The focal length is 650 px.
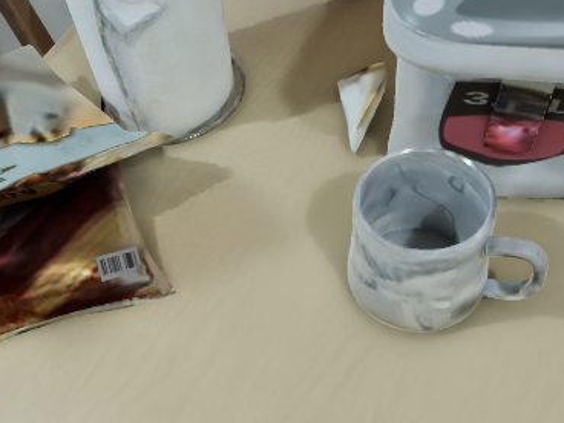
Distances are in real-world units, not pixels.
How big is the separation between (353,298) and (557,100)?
0.690ft

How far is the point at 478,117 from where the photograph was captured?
0.53 meters

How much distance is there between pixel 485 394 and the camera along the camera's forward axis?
18.93 inches

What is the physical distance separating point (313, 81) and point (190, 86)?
0.466 feet

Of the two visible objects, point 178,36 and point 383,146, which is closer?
point 178,36

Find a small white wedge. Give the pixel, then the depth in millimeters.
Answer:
(367, 100), 615 millimeters

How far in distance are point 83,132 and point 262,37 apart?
10.09 inches

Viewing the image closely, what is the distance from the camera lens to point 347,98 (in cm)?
65.1

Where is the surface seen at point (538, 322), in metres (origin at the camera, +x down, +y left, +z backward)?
(0.084, -0.191, -0.510)

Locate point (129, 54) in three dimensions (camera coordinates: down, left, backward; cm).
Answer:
(-14.0, 13.5, -56.9)

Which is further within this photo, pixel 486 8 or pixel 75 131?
pixel 75 131

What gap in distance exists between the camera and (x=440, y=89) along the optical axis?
0.51 metres

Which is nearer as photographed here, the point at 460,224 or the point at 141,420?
the point at 141,420

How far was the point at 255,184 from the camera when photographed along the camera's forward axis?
0.62 metres

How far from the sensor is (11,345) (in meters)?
0.54

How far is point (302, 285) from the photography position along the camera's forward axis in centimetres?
54.9

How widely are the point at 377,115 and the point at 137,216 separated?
255mm

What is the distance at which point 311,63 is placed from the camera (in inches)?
28.01

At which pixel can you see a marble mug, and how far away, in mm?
(452,218), 541 mm
